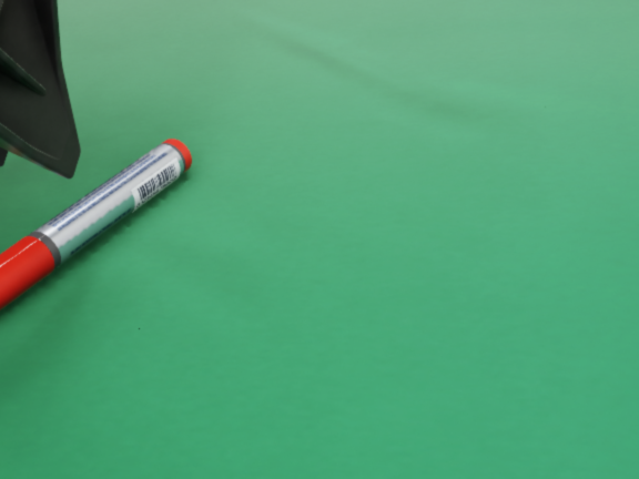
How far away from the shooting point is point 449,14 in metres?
0.612

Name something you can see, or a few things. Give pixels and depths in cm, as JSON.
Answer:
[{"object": "red marker cap", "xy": [27, 252], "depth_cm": 38.7}]

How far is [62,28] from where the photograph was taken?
0.695 m

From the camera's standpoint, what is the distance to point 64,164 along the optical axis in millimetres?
376

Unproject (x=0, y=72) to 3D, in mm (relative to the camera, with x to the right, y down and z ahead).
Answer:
(-107, -56, 340)

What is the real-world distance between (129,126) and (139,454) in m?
0.260

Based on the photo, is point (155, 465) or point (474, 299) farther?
point (474, 299)

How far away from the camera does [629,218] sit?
380 millimetres

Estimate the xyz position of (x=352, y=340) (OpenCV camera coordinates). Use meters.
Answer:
(0.011, 0.034, 0.336)

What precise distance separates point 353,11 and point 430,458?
0.414 m

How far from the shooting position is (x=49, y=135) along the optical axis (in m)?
0.366

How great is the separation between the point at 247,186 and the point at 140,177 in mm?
47

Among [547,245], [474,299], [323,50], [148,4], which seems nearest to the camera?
[474,299]

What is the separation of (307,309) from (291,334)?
15 millimetres

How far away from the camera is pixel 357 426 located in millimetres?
299

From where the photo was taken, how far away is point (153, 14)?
0.693 m

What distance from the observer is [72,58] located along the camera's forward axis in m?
0.638

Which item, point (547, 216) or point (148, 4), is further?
point (148, 4)
